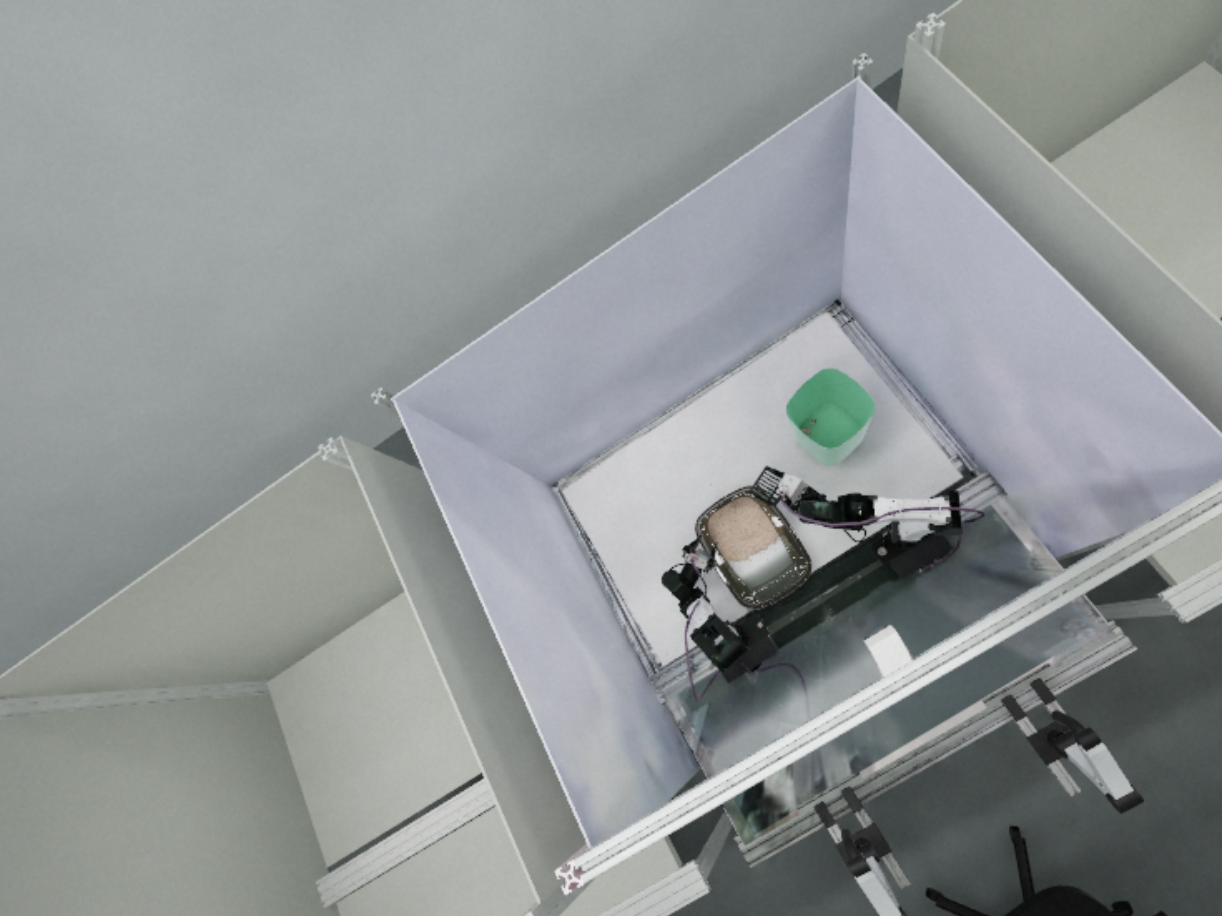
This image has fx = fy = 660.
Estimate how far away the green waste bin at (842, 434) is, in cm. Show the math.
Real span ~ 26.8 cm
Opposite edges: (800, 445), (860, 385)
Span in pixels = sqrt((860 - 800)**2 + (445 - 385)**2) = 85 px
Depth = focal length * real span / span in pixels = 660 * 26.8 / 85 = 208.1 cm
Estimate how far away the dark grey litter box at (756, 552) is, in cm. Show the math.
Real span ~ 35.8 cm
Opposite edges: (720, 498), (785, 596)
Span in pixels = sqrt((785 - 720)**2 + (596 - 498)**2) = 118 px
Depth = focal length * real span / span in pixels = 660 * 35.8 / 118 = 200.2 cm
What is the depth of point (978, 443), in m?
1.93
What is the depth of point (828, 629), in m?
2.00
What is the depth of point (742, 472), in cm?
219.3
